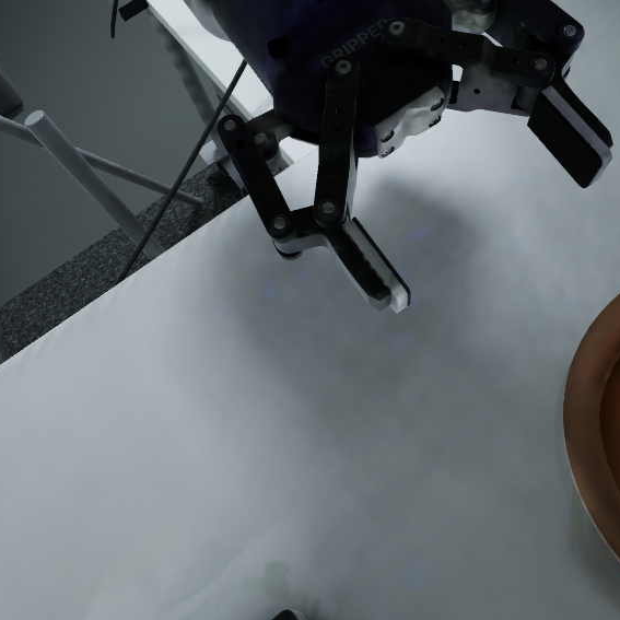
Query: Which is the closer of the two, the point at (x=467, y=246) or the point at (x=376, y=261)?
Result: point at (x=376, y=261)
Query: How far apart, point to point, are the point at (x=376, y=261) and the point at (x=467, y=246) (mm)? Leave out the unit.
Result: 129
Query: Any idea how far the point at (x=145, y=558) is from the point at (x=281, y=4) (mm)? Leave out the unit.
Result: 257
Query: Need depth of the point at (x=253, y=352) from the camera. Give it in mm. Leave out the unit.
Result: 341
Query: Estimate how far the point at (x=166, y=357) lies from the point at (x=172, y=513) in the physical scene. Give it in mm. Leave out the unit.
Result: 90
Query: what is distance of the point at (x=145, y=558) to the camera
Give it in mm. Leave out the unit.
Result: 300
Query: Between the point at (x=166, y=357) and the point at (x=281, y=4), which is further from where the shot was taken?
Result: point at (x=166, y=357)
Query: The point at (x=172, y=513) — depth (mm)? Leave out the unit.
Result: 308
